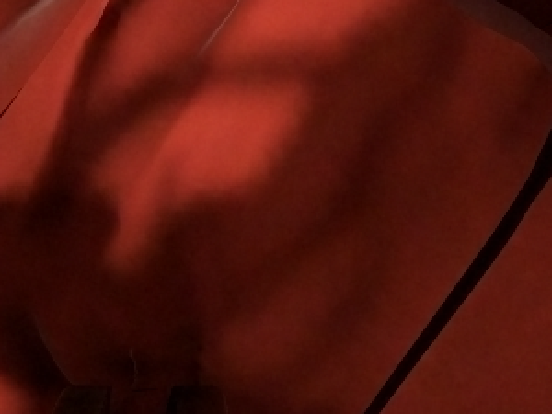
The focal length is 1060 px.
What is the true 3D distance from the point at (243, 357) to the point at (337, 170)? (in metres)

Roughly 0.030 m in a straight line.

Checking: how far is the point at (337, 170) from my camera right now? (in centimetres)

Close to 15.4 cm.

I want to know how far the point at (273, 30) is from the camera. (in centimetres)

It's 16.0 cm away.

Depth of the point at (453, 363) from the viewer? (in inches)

Estimated at 6.0 in.

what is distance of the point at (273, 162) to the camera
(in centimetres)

Around 15.6 cm.

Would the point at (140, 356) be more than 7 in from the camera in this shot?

no

